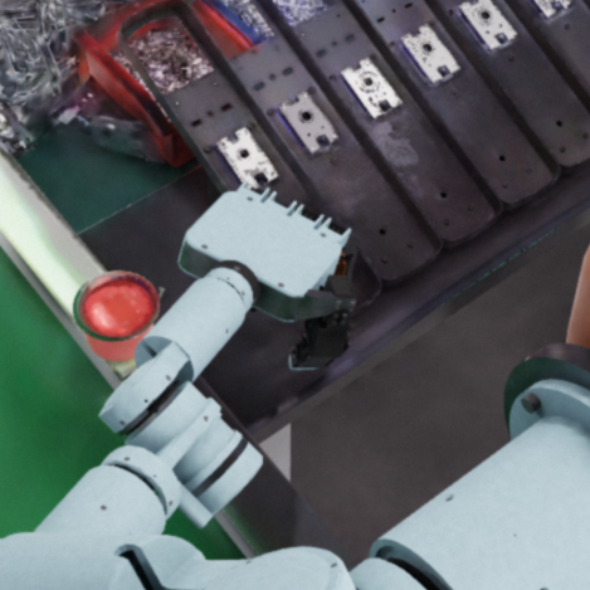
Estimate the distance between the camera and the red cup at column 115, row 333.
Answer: It's roughly 1.52m from the lens.
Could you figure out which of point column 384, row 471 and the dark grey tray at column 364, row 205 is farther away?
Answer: Point column 384, row 471 lies farther out.
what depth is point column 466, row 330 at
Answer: Its depth is about 2.55m.
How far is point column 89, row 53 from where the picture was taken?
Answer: About 1.71m from the camera.
